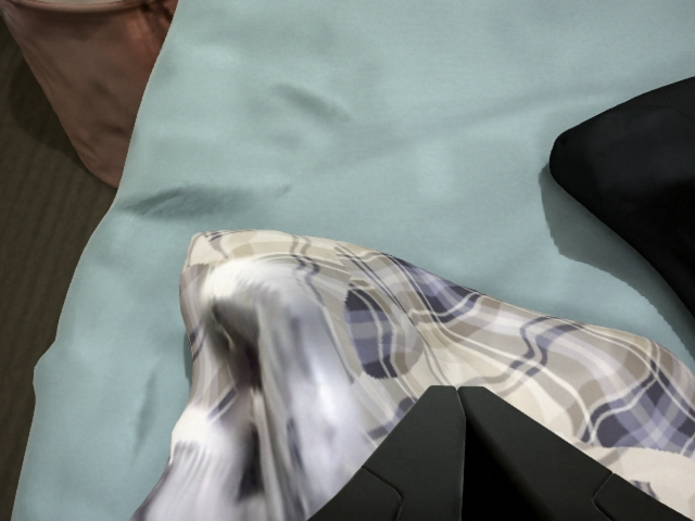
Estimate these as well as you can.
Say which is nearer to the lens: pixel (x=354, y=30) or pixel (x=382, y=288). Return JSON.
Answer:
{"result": "pixel (x=382, y=288)"}
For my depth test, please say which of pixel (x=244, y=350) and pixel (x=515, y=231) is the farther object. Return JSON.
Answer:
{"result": "pixel (x=515, y=231)"}
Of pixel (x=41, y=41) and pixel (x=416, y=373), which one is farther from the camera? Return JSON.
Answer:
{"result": "pixel (x=41, y=41)"}
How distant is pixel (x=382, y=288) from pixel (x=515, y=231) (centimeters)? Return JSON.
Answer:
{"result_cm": 12.6}
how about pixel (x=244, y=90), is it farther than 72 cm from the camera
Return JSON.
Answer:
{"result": false}
